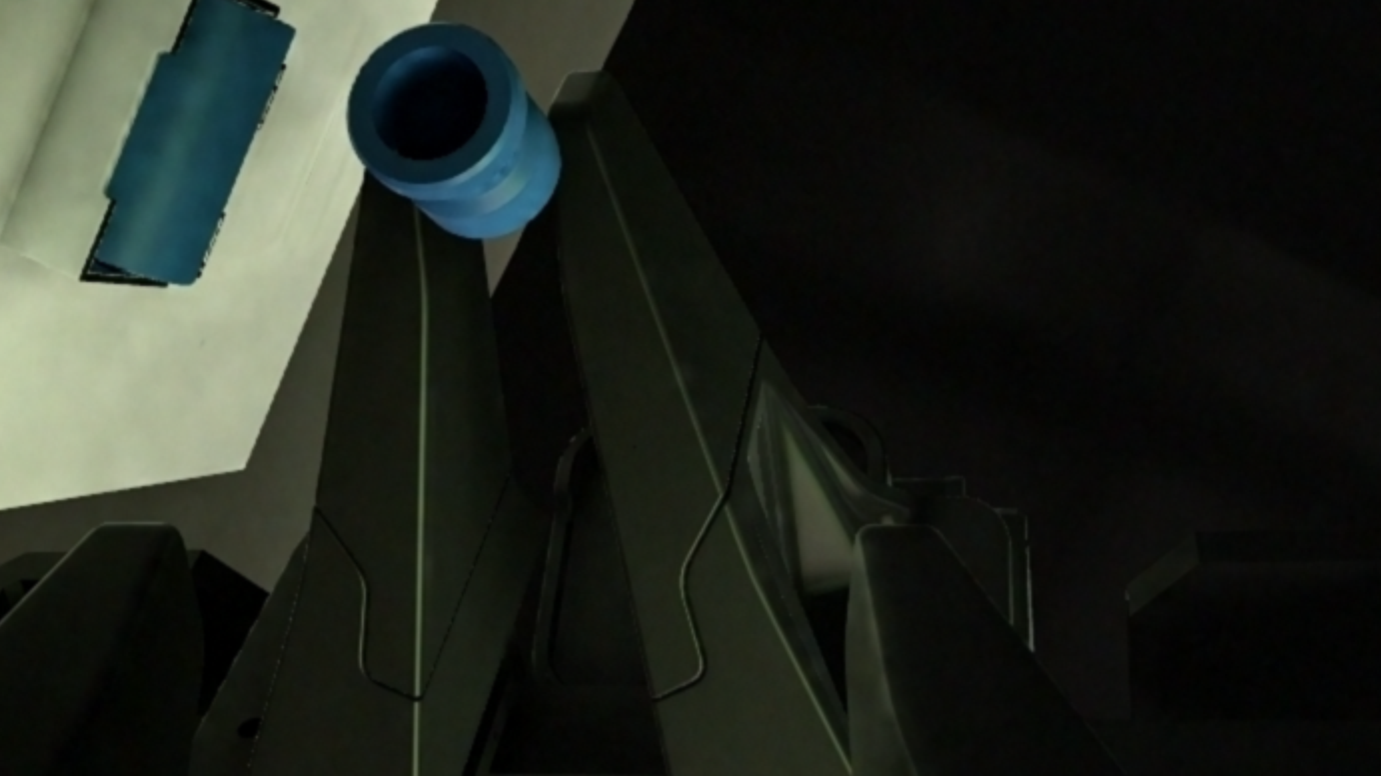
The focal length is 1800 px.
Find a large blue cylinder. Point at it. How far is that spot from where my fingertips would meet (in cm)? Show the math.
Where the fingertips would meet: at (523, 591), depth ≈ 9.9 cm
Large blue cylinder: at (186, 143), depth ≈ 35.6 cm
Forward = object depth − fingertip depth = 35.6 − 9.9 = 25.7 cm
Right of the fingertips ≈ -8.4 cm
Down from the fingertips ≈ -4.9 cm
Total distance = √(forward² + right² + down²) = √(25.7² + (-8.4)² + (-4.9)²) = 27.5 cm
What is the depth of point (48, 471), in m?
0.420
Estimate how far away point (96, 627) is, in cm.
8.5
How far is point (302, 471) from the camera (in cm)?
61.0
